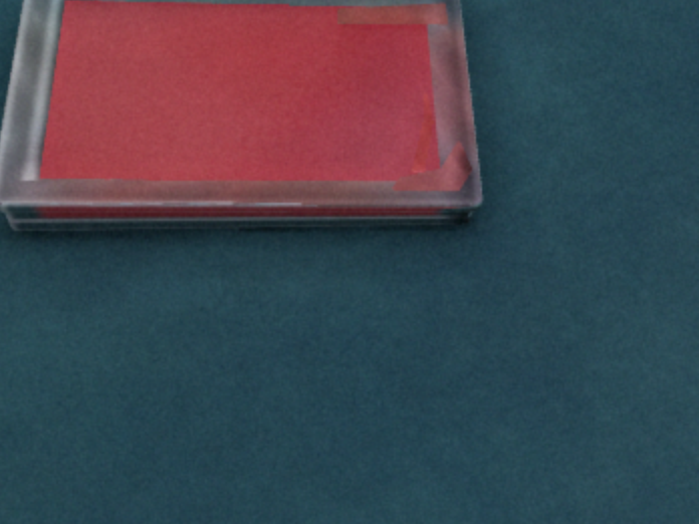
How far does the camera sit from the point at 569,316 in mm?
314

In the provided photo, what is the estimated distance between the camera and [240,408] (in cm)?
29.8

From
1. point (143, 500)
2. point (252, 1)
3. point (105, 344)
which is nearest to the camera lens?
point (143, 500)

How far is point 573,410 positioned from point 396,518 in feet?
0.18

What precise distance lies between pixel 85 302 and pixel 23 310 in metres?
0.02

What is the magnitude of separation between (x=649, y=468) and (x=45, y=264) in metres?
0.17

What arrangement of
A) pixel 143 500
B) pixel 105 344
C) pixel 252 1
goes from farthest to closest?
pixel 252 1 → pixel 105 344 → pixel 143 500

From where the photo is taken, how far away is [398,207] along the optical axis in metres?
0.32

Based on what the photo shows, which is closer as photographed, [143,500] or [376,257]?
[143,500]

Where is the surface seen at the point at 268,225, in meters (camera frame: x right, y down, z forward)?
(-0.022, -0.010, 0.329)

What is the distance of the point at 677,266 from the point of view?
0.32m

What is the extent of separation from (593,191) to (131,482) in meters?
0.15

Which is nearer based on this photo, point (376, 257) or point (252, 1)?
point (376, 257)

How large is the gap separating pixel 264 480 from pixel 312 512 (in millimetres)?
14

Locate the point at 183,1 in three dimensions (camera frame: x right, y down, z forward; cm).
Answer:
(-4.9, -7.8, 36.1)

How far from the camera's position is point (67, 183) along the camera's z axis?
32.0 centimetres

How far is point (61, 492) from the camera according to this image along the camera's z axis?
0.28 m

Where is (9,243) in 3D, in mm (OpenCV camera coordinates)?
(-91, -5, 327)

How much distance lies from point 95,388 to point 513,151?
137 millimetres

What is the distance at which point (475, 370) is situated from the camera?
0.30 meters

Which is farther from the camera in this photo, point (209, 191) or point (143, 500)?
point (209, 191)

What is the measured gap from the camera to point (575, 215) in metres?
0.33

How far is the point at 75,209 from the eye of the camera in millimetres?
319
